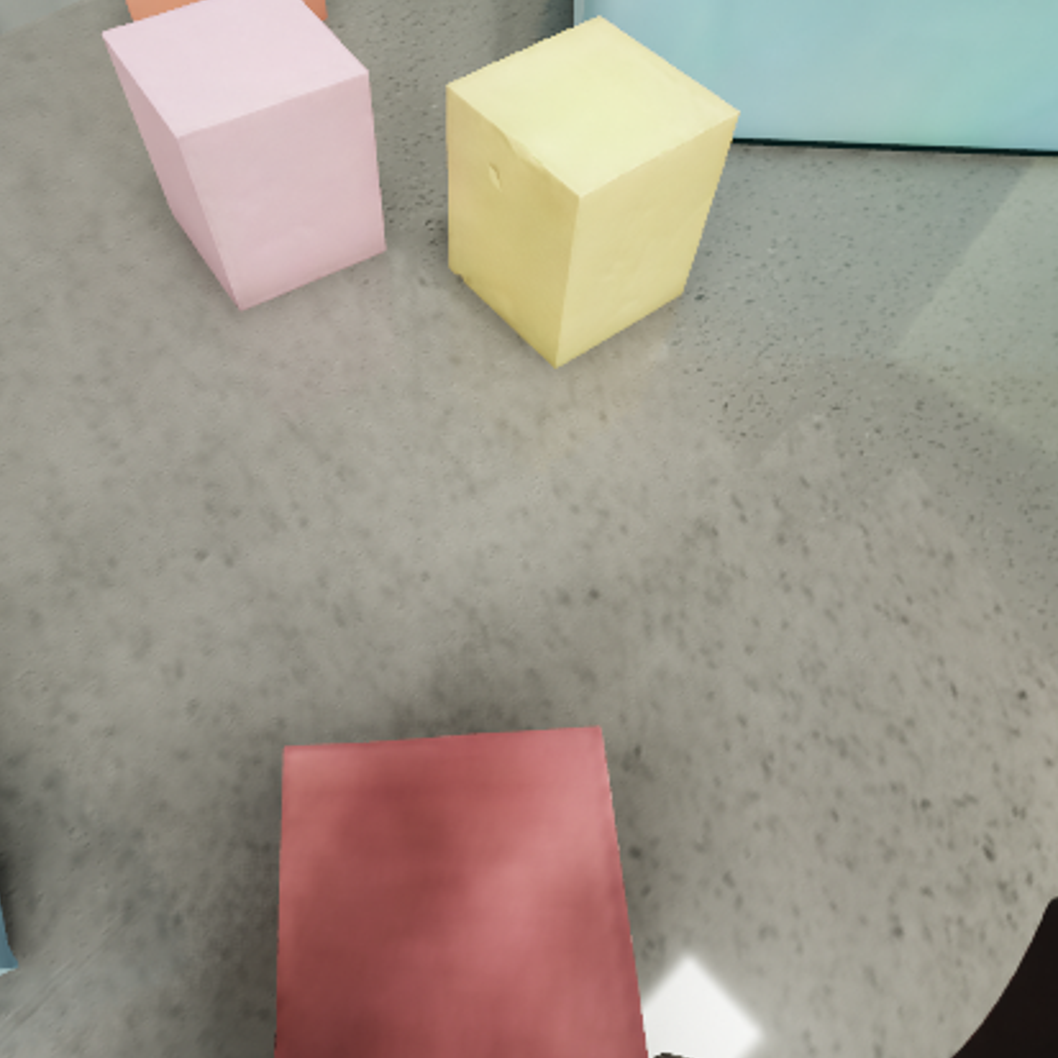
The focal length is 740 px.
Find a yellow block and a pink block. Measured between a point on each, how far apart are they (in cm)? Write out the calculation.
Yellow block: at (595, 206), depth ~ 19.8 cm
Pink block: at (280, 139), depth ~ 21.8 cm
Gap in the image plane ~ 9.5 cm
Depth gap = 21.8 - 19.8 = 2.0 cm
Distance = sqrt(gap in the image plane**2 + depth gap**2) = sqrt(9.5**2 + 2.0**2) = 9.7 cm
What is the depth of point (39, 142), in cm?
29.3
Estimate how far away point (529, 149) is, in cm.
20.0
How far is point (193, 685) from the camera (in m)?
0.20
